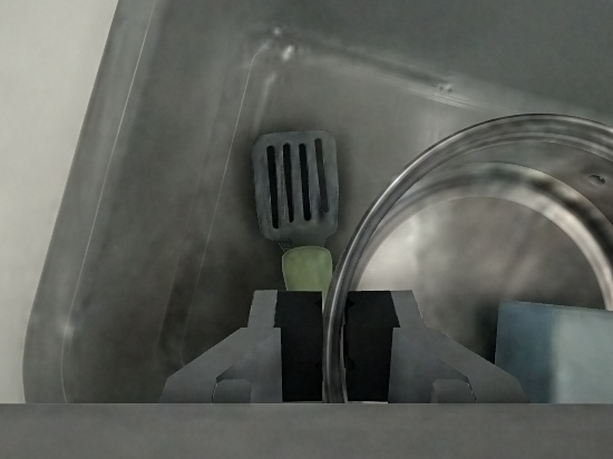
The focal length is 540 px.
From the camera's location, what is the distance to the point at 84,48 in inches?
5.89

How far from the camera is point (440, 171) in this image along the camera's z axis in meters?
0.137

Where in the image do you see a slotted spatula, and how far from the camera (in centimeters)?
(308, 264), 19.6 centimeters

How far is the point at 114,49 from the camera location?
0.144 m

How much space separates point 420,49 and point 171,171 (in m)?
0.108

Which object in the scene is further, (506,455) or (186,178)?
(186,178)

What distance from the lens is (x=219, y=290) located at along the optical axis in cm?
20.9

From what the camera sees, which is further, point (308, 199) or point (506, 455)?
point (308, 199)

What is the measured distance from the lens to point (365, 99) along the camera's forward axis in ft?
0.739

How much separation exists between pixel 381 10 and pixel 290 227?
0.085 meters

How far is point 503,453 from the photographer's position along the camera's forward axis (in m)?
0.061

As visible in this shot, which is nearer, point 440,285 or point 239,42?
point 440,285

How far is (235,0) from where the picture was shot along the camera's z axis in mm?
194

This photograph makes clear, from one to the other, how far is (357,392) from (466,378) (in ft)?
0.093

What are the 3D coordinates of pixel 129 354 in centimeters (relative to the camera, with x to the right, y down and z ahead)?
(-5.6, 4.0, 17.1)

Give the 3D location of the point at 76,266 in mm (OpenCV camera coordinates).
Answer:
(-58, 9, 137)

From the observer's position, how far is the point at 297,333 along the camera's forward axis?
0.103 metres

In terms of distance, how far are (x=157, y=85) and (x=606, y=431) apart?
13.6cm
